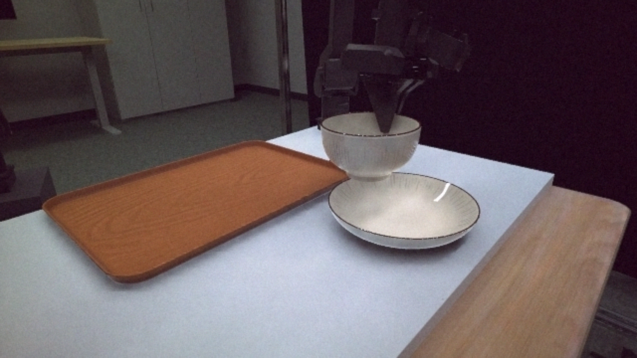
[request] What's the range from the camera to the brown wood grain tray near column 135, row 206? Answer in a sentence.
[reply] The distance from the camera to the brown wood grain tray near column 135, row 206 is 52.5 cm.
[request] What's the range from the camera to the white plate near column 438, row 219? Answer in a sentence.
[reply] The distance from the camera to the white plate near column 438, row 219 is 47.5 cm.
[request] What's the range from the camera to pixel column 442, row 205? Answer in a sentence.
[reply] The distance from the camera to pixel column 442, row 205 is 50.2 cm.
